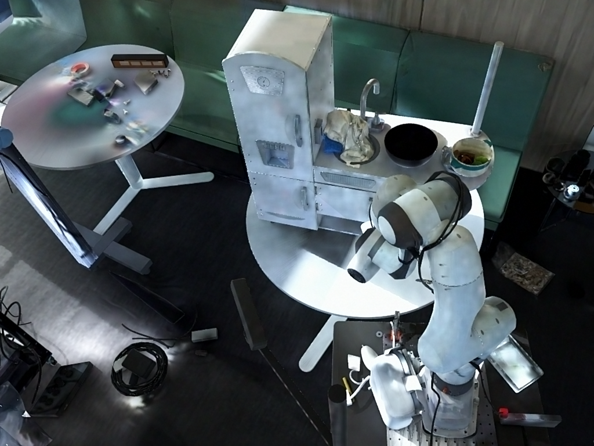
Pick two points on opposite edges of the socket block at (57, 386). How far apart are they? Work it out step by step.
Real span ≈ 14.7 cm
Edges: (49, 381), (73, 396)
Span in the image = √((73 − 49)² + (396 − 381)²) = 28 px
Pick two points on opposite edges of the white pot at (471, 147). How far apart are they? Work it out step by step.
Real span ≈ 12.1 cm
Edges: (450, 154), (491, 159)
Span in the image = √((491 − 450)² + (159 − 154)²) = 41 px
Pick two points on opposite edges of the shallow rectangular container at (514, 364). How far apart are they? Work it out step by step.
Real span ≈ 10.4 cm
Edges: (501, 376), (527, 353)
Span in the image = √((527 − 501)² + (376 − 353)²) = 35 px
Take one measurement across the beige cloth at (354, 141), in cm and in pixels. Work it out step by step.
Real span ≈ 21.5 cm
Edges: (334, 110), (366, 160)
Span in the image = √((366 − 334)² + (160 − 110)²) = 59 px
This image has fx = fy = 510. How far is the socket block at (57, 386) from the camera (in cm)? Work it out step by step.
Distance from the camera = focal length × real span ÷ span in the image = 510 × 14.7 ÷ 28 = 267.8 cm
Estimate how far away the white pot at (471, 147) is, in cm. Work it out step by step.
Distance from the camera = focal length × real span ÷ span in the image = 510 × 12.1 ÷ 41 = 150.5 cm
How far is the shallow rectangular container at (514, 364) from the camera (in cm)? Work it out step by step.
Distance from the camera = focal length × real span ÷ span in the image = 510 × 10.4 ÷ 35 = 151.5 cm
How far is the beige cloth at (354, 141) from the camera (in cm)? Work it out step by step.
Distance from the camera = focal length × real span ÷ span in the image = 510 × 21.5 ÷ 59 = 185.8 cm
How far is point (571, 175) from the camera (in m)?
2.647
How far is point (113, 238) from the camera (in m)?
3.009
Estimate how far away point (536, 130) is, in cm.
292.5
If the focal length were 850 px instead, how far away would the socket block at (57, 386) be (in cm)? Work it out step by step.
Distance from the camera = focal length × real span ÷ span in the image = 850 × 14.7 ÷ 28 = 446.2 cm
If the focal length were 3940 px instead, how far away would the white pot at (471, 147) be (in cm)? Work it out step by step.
Distance from the camera = focal length × real span ÷ span in the image = 3940 × 12.1 ÷ 41 = 1162.8 cm
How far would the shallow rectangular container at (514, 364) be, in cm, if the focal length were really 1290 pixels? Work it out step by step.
Distance from the camera = focal length × real span ÷ span in the image = 1290 × 10.4 ÷ 35 = 383.3 cm
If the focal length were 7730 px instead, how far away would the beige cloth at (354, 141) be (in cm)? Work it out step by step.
Distance from the camera = focal length × real span ÷ span in the image = 7730 × 21.5 ÷ 59 = 2816.9 cm
